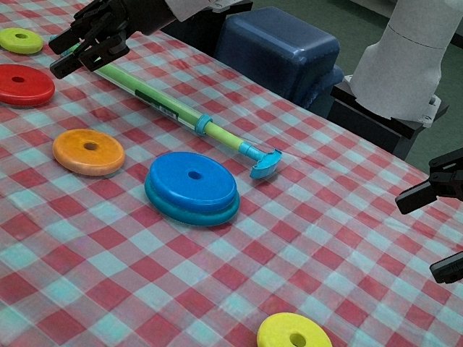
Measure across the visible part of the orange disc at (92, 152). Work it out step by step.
Physical size ≈ 8.6 cm
Edge pixels: (52, 145), (124, 159)
Size in pixels = √((124 − 52)² + (159 − 145)²) = 73 px
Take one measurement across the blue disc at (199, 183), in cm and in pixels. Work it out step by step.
Physical size ≈ 10.7 cm
Edge pixels: (149, 167), (235, 195)
Size in pixels = √((235 − 149)² + (195 − 167)²) = 90 px
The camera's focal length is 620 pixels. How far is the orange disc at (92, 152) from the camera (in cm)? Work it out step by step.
Depth = focal length × physical size / size in pixels = 620 × 8.6 / 73 = 73.0 cm
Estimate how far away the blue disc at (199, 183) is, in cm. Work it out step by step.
Depth = focal length × physical size / size in pixels = 620 × 10.7 / 90 = 73.7 cm
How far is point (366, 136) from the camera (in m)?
1.126
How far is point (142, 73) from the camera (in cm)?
100.0
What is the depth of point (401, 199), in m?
0.606
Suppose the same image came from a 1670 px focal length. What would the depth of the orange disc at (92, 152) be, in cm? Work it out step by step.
Depth = focal length × physical size / size in pixels = 1670 × 8.6 / 73 = 196.7 cm
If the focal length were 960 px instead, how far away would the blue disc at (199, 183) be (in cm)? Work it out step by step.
Depth = focal length × physical size / size in pixels = 960 × 10.7 / 90 = 114.1 cm
